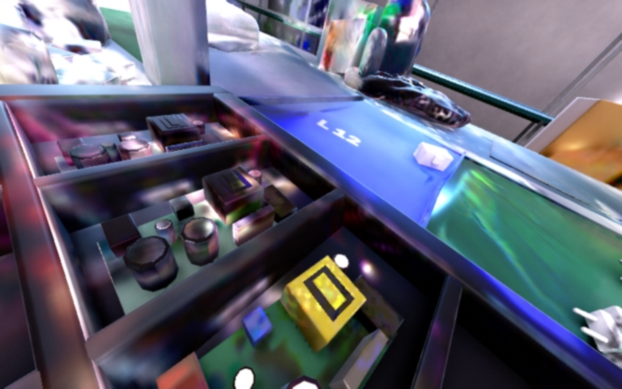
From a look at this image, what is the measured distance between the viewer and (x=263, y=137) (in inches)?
5.50

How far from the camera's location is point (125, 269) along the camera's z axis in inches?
2.87

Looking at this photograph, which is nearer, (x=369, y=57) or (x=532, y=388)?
(x=532, y=388)

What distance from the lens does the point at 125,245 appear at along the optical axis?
0.242ft

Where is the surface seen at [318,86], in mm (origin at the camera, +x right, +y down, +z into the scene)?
(21, -296, 548)

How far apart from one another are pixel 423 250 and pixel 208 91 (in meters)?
0.19

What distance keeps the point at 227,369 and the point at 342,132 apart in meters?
0.34

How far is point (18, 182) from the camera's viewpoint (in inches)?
2.79

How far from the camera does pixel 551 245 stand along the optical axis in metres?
0.27

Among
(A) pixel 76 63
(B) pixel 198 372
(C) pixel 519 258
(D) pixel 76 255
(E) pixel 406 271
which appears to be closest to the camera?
(B) pixel 198 372

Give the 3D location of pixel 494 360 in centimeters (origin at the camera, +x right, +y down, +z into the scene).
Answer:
(8.0, 7.2, 8.7)

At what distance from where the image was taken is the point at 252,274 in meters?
0.08

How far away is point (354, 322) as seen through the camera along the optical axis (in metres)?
0.08

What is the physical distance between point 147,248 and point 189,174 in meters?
0.05

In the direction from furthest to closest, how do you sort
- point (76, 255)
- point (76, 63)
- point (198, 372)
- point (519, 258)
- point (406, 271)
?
point (76, 63), point (519, 258), point (406, 271), point (76, 255), point (198, 372)

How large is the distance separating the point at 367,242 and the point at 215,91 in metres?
0.17

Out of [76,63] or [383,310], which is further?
[76,63]

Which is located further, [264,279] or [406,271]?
[406,271]

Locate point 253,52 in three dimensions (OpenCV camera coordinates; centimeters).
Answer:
(-19.0, -46.6, 65.6)

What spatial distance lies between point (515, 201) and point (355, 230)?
402 mm

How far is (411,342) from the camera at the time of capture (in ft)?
0.28

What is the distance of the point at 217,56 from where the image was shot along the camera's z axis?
50.8 centimetres

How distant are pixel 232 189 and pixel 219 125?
108 millimetres
